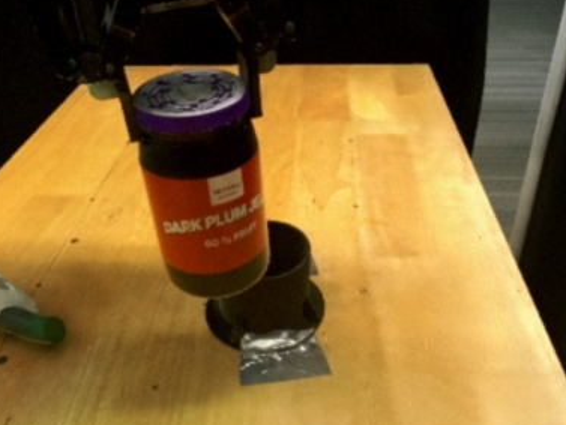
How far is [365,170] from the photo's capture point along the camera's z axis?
2.278 feet

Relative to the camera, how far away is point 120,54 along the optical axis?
0.286 metres

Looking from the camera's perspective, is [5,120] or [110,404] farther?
[5,120]

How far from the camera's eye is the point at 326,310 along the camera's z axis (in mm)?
498

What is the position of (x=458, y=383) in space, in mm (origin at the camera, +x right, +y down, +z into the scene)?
(134, 130, 427)

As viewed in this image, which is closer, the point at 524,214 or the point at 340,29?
the point at 340,29

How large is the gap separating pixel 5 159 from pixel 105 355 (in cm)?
85.4

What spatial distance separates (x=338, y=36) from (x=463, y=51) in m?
0.233

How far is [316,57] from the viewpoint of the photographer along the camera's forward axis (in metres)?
1.043

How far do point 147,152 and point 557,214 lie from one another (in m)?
0.964

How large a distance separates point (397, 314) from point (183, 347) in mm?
183

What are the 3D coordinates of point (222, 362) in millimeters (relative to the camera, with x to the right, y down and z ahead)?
(-47, 119, 454)

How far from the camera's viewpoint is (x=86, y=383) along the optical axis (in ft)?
1.456

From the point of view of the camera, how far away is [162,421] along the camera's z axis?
413 millimetres

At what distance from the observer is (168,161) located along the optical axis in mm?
310

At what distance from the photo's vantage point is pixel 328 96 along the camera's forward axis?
0.886m

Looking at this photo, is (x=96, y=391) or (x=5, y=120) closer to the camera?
(x=96, y=391)
